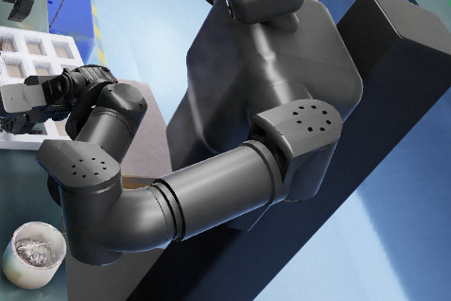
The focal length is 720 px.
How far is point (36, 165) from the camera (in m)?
1.37
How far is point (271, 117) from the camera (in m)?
0.96
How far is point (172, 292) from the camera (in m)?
1.53
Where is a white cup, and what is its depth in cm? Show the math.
Position in the image: (12, 264)
Edges: (18, 285), (49, 224)
Size in pixels = sqrt((49 - 18)**2 + (285 - 224)**2) = 68 px
Actual size ~ 10.6 cm
Distance = focal length * actual size / size in pixels = 720 * 10.6 / 68 = 112.2 cm
